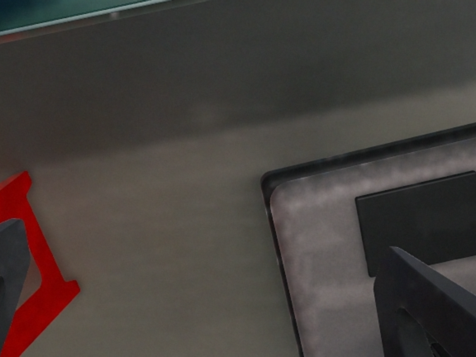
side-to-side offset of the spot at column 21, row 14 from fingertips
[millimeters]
88 to the left
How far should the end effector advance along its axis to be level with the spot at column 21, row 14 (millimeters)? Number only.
125
